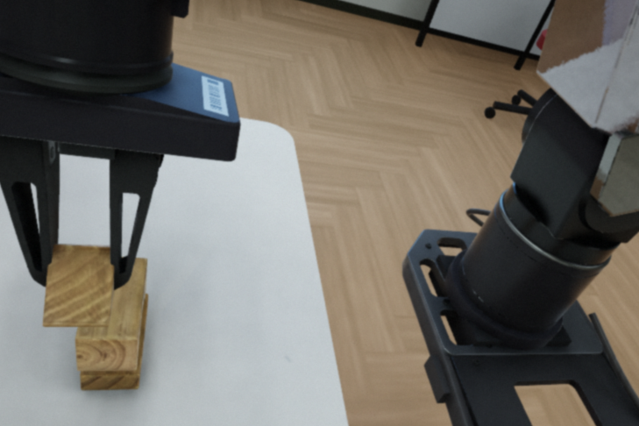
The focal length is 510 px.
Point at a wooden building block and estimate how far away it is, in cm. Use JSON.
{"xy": [82, 269], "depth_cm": 21.5}
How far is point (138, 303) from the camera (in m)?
0.284
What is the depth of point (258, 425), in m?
0.301
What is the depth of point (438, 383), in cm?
32.5
